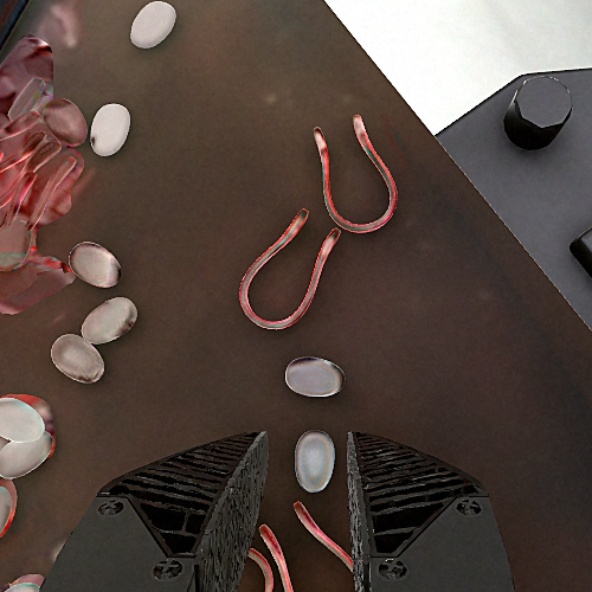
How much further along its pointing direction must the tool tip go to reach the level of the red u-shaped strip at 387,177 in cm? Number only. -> 4.7
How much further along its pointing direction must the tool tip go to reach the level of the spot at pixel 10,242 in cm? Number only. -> 3.5
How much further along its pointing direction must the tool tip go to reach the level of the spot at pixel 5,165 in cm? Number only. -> 4.2
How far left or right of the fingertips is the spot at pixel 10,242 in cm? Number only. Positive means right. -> -9.3
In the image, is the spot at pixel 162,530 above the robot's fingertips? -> no
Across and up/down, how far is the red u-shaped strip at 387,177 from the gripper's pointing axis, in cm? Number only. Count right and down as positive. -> (+2.4, -7.1)
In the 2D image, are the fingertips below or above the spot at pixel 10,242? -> below
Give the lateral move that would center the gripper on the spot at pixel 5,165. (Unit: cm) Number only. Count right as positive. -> -9.4
